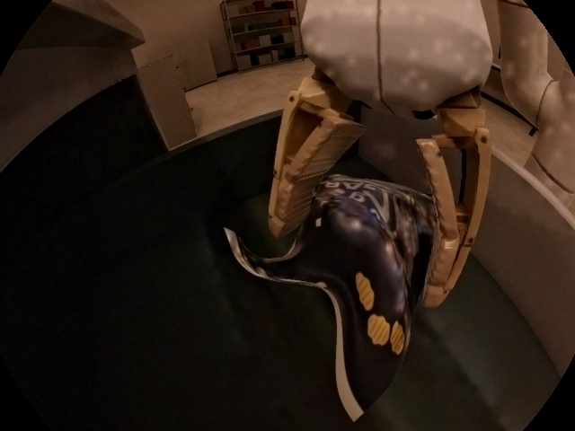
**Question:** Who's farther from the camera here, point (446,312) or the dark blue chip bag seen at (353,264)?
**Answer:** point (446,312)

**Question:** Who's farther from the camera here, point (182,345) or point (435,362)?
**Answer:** point (182,345)

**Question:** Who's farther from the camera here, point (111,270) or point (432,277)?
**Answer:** point (111,270)

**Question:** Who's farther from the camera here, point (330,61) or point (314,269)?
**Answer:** point (314,269)

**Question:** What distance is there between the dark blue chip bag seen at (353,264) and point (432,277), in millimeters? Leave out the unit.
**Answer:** 41

